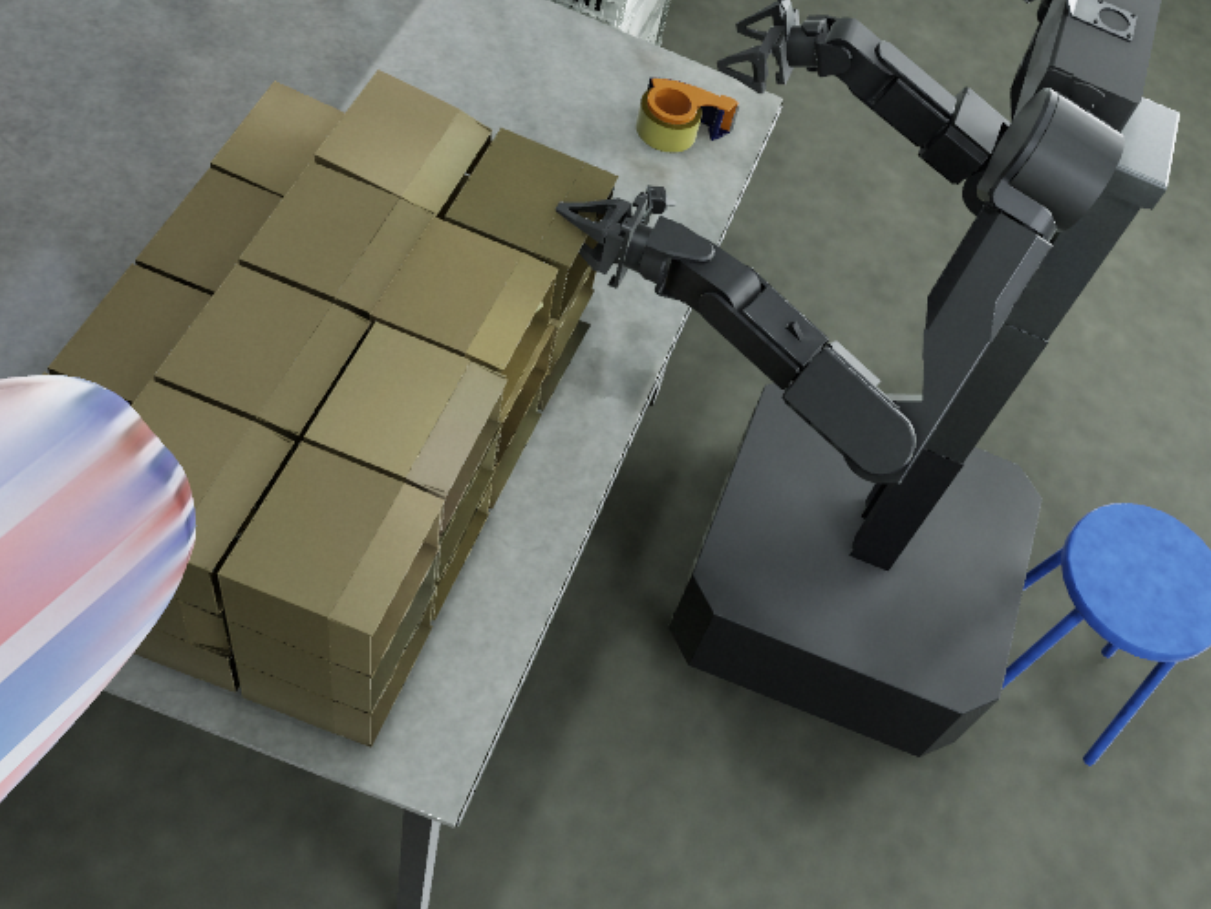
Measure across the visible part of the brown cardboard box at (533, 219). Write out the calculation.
Physical span ≈ 16.1 cm
Edge pixels: (465, 183), (581, 244)
Apparent span = √((581 - 465)² + (244 - 183)²) = 131 px
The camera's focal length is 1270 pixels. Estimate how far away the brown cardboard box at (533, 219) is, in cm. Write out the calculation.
Distance from the camera = focal length · physical span / apparent span = 1270 · 16.1 / 131 = 156.1 cm
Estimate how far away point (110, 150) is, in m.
1.814
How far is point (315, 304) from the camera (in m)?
1.406
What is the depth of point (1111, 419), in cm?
304.9
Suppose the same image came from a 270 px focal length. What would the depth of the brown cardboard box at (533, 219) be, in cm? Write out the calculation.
Distance from the camera = focal length · physical span / apparent span = 270 · 16.1 / 131 = 33.2 cm
